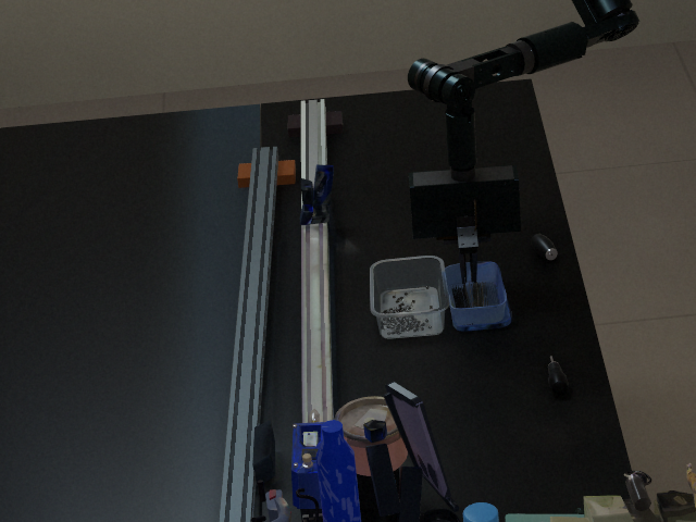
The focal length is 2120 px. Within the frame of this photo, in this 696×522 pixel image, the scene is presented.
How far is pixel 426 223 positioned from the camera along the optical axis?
295.0 centimetres

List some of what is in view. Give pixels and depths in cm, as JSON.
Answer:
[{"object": "tall blue bottle", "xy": [340, 460], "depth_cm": 239.7}, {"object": "clear container", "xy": [417, 272], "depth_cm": 304.0}, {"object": "black barrel-shaped cylinder", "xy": [539, 246], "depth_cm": 308.3}, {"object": "black tool handle", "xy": [556, 373], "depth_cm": 279.0}]

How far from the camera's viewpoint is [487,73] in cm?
292.9

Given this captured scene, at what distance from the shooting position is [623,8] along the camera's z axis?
3.076 meters

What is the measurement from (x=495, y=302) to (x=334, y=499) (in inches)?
25.36

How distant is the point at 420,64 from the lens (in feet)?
9.537

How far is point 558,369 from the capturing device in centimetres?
280.6

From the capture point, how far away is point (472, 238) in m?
2.939

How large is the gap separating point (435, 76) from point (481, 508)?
2.276ft

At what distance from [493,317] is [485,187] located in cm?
18.0

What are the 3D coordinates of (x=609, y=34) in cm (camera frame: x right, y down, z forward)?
(37.7, -32.7, 306.3)

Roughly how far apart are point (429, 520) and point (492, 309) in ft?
1.452

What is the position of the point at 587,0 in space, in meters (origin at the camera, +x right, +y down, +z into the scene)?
(0.345, -0.375, 3.057)

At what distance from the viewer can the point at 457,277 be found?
3.040 meters

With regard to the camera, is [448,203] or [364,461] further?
[448,203]

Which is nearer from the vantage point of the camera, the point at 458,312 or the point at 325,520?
the point at 325,520

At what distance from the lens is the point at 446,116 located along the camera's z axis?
2884 mm
